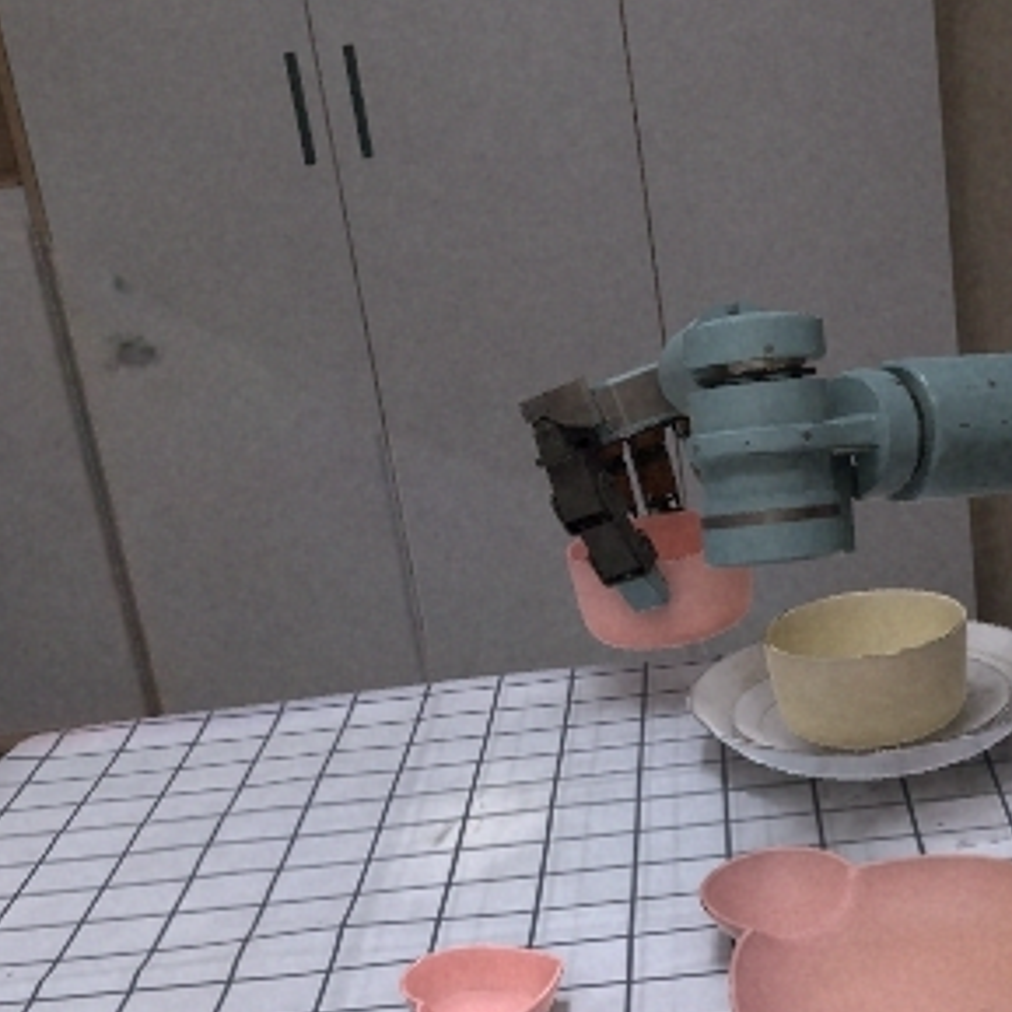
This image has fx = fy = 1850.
Looking at the beige bowl near (831, 677), how wide is it (millimeters)? 102 mm.
Based on this photo, what's the distance between the large white plate near (712, 705) and the beige bowl near (831, 677) (millimeters)? 99 mm.
distance from camera to the large white plate near (712, 705) (millimeters)? 1019 mm.
